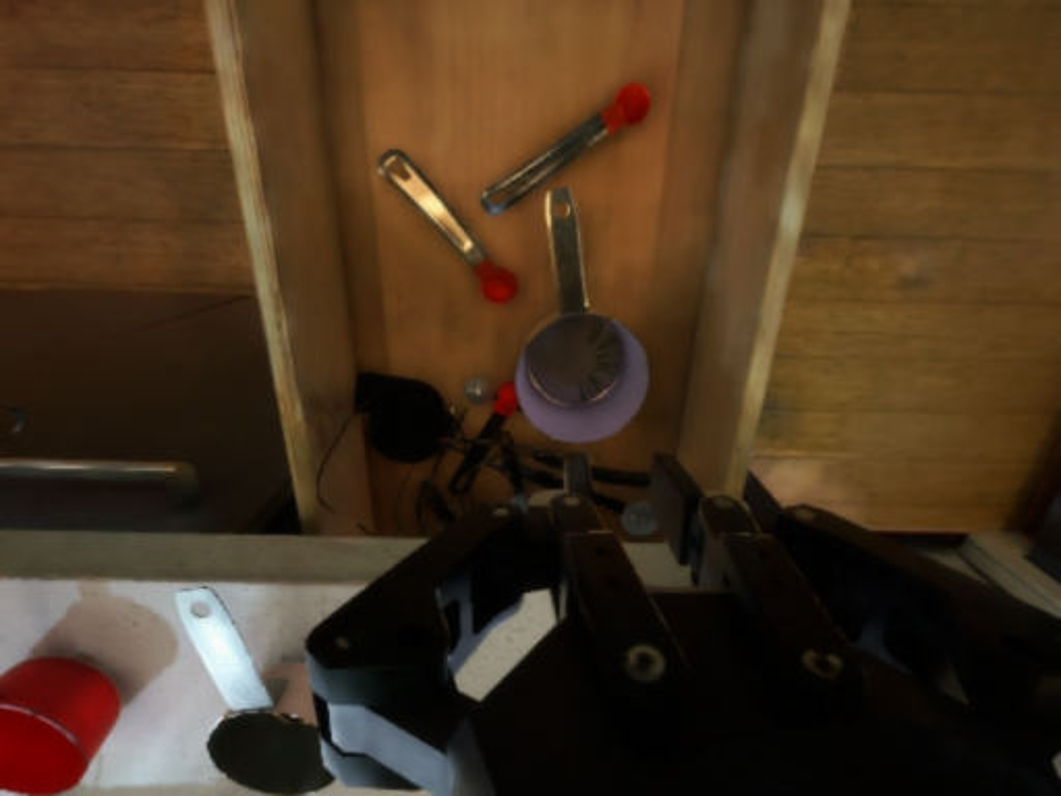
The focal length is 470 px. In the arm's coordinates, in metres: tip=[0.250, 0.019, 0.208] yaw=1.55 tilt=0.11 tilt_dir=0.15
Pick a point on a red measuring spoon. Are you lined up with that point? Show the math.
Red measuring spoon: pixel (583, 135)
Going straight down, the gripper lands at: (573, 344)
Gap right in the picture ≈ -0.001 m
Gap up in the picture ≈ 0.128 m
Picture right, in the arm's axes = (cos(yaw), sin(yaw)) = (cos(1.55), sin(1.55)) = (0.021, 1.000)
Picture up, in the arm's axes = (-sin(yaw), cos(yaw)) = (-1.000, 0.021)
Move = gap right * picture right + gap up * picture up = -0.001 * (0.021, 1.000) + 0.128 * (-1.000, 0.021) = (-0.128, 0.002) m
Target = tip + move = (0.250, 0.019) + (-0.128, 0.002) = (0.122, 0.021) m
Distance to move = sqrt((-0.128)^2 + 0.002^2) = 0.128 m
Lined up (within 0.02 m)? 0.128 >= 0.02, so no
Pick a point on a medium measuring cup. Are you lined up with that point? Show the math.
Medium measuring cup: pixel (270, 716)
Going straight down, the gripper lands at: (573, 344)
Gap right in the picture ≈ -0.167 m
Gap up in the picture ≈ -0.161 m
Picture right, in the arm's axes = (cos(yaw), sin(yaw)) = (cos(1.55), sin(1.55)) = (0.021, 1.000)
Picture up, in the arm's axes = (-sin(yaw), cos(yaw)) = (-1.000, 0.021)
Move = gap right * picture right + gap up * picture up = -0.167 * (0.021, 1.000) + (-0.161) * (-1.000, 0.021) = (0.157, -0.170) m
Target = tip + move = (0.250, 0.019) + (0.157, -0.170) = (0.407, -0.151) m
Distance to move = sqrt(0.157^2 + (-0.170)^2) = 0.231 m
Lined up (within 0.02 m)? 0.231 >= 0.02, so no
